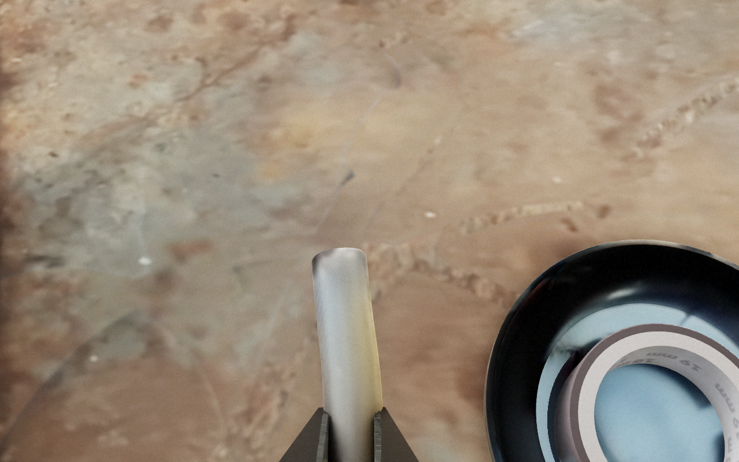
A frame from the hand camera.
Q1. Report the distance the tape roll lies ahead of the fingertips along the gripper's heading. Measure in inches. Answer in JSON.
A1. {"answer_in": 1.7}

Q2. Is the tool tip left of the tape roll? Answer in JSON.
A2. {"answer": true}

